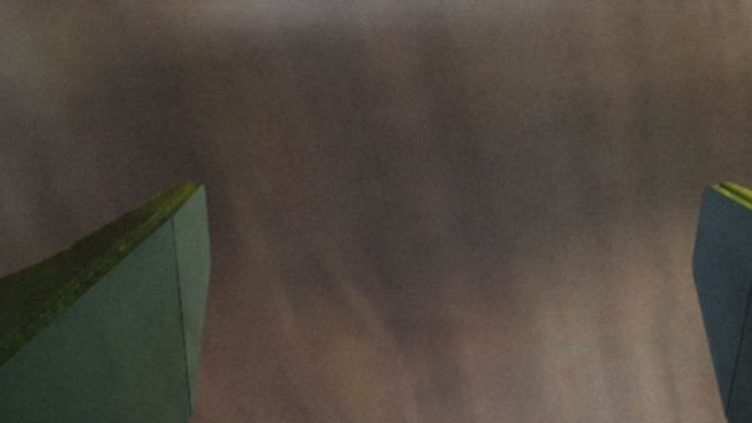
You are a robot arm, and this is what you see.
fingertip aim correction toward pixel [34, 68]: 12.8 centimetres to the left, then 1.2 centimetres up
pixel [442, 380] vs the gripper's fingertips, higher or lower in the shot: Lower
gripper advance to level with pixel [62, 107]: 15.7 centimetres
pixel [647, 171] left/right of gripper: Right
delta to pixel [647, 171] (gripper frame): 9.0 centimetres to the right, then 2.6 centimetres down, then 16.4 centimetres forward
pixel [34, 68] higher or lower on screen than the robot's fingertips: Higher
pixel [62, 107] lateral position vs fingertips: 12.1 centimetres to the left
